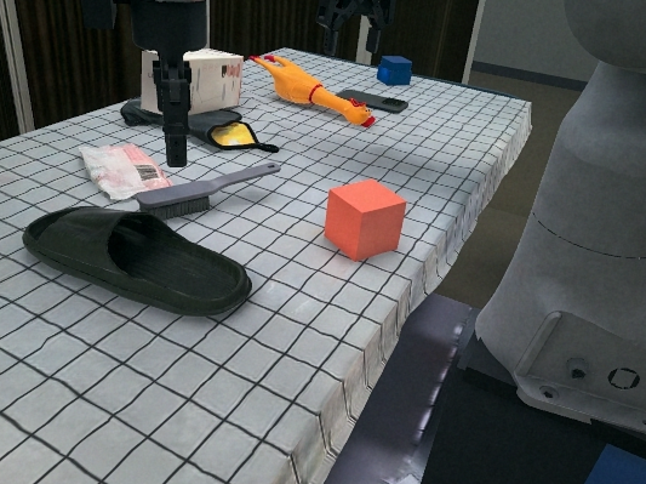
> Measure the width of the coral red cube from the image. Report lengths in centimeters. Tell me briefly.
Roughly 9.5 centimetres.
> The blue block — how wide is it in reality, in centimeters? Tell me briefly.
About 8.3 centimetres.
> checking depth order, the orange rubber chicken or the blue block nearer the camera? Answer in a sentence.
The orange rubber chicken is nearer the lens.
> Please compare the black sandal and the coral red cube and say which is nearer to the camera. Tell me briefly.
Should be the black sandal.
